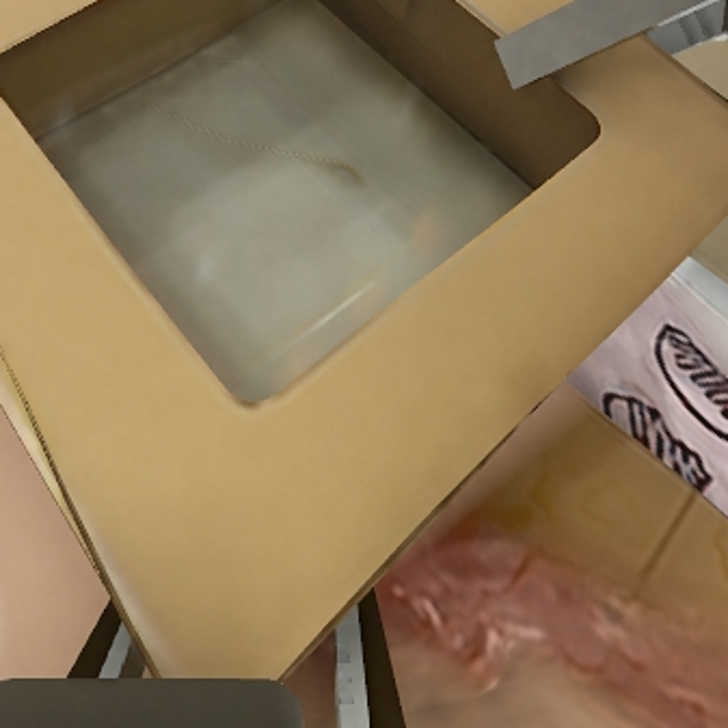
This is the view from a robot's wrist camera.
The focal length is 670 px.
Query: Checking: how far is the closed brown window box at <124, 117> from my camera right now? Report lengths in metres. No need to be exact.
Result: 0.13
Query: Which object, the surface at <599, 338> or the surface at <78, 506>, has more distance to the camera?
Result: surface at <599, 338>
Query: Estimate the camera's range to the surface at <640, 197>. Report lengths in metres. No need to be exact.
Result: 0.14
